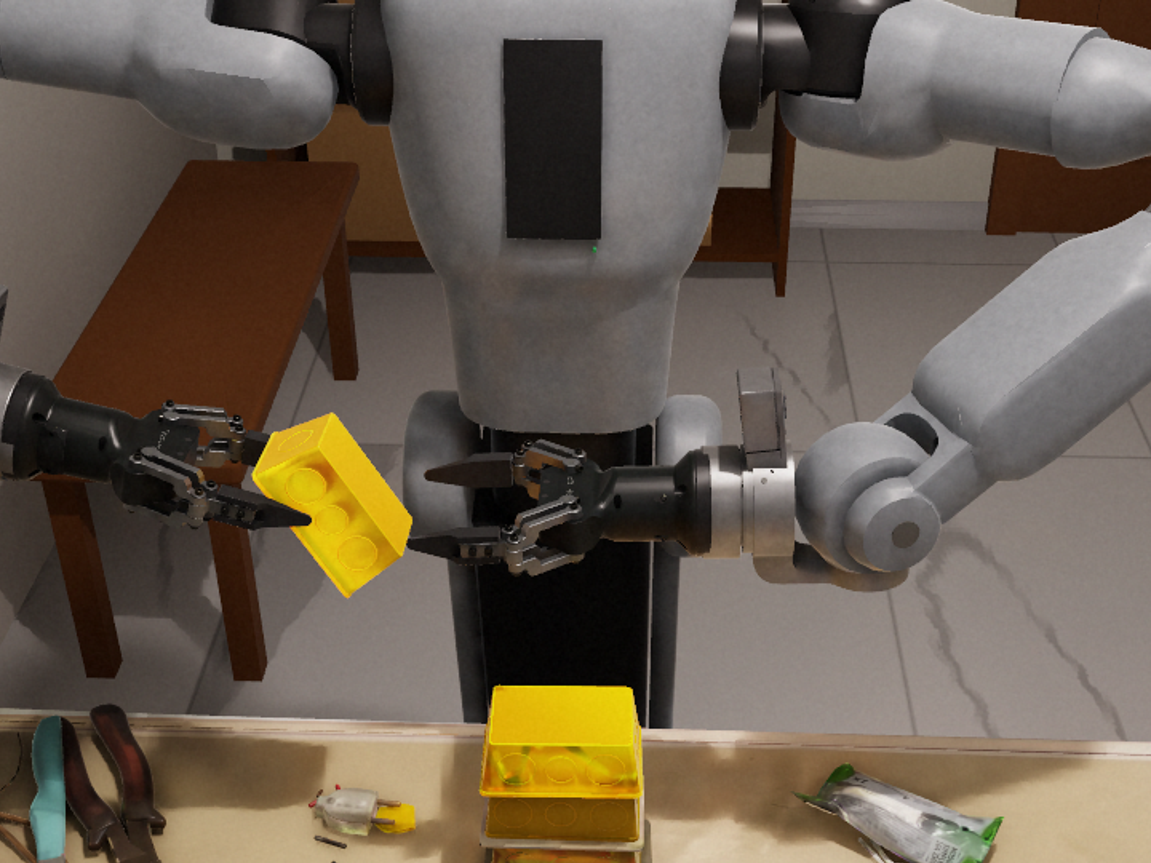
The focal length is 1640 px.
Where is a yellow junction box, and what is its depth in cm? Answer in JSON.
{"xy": [328, 459], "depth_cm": 103.7}
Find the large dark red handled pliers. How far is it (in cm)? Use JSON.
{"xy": [141, 815], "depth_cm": 115.7}
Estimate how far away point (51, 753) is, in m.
1.20
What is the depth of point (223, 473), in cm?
231.3
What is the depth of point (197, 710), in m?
2.54
